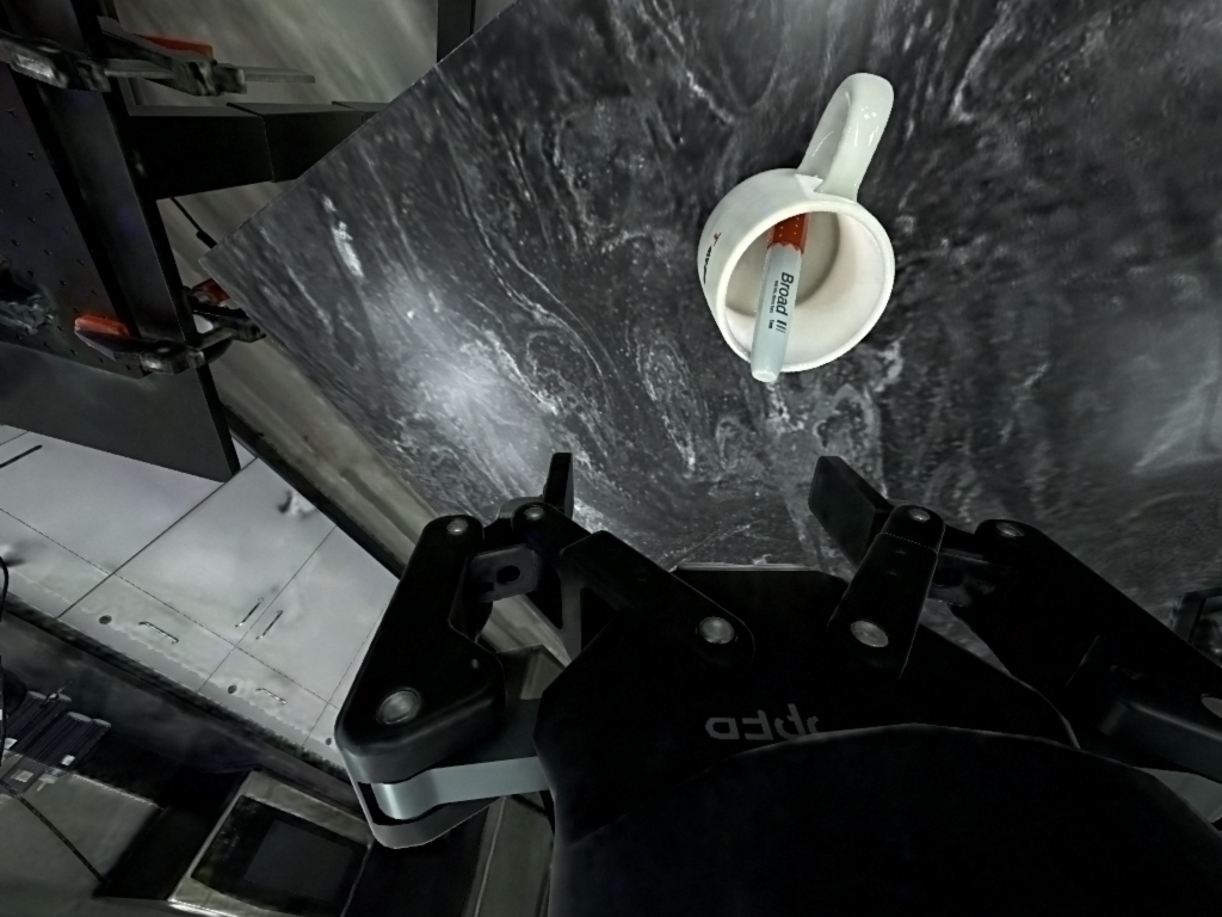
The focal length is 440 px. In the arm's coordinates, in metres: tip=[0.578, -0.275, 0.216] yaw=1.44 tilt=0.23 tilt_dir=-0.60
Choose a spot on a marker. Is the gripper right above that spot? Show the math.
Marker: pixel (765, 336)
Where the gripper would land: (680, 293)
Gap right in the image ≈ 0.044 m
Gap up in the image ≈ 0.011 m, after correcting for the viewing angle (in raw pixels, the point is below the landing spot)
Image right, in the arm's axes = (cos(yaw), sin(yaw)) = (cos(1.44), sin(1.44)) = (0.130, 0.991)
Image up, in the arm's axes = (-sin(yaw), cos(yaw)) = (-0.991, 0.130)
Move = gap right × image right + gap up × image up = 0.044 × (0.130, 0.991) + 0.011 × (-0.991, 0.130) = (-0.005, 0.045) m
Target = tip + move = (0.578, -0.275) + (-0.005, 0.045) = (0.573, -0.230) m
Length of the move = √((-0.005)² + 0.045²) = 0.045 m
Lined up (within 0.02 m)? 0.045 ≥ 0.02, so no
